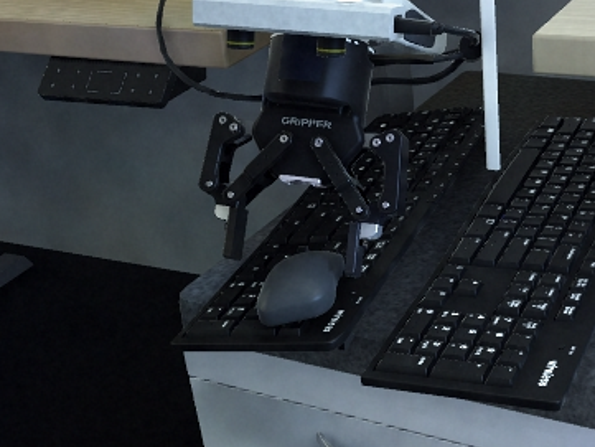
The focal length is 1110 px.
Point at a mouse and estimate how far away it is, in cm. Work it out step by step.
Position in the image: (317, 281)
Edge pixels: (266, 278), (334, 299)
Size in pixels = √((334 - 266)² + (299 - 278)²) = 71 px
Real size ≈ 5.1 cm
Distance = focal length · real size / size in pixels = 1110 · 5.1 / 71 = 79.7 cm
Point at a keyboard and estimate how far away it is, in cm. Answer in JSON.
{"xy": [533, 282], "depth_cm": 80.0}
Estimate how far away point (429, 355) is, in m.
0.737
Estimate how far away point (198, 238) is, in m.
2.056
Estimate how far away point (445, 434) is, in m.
0.816
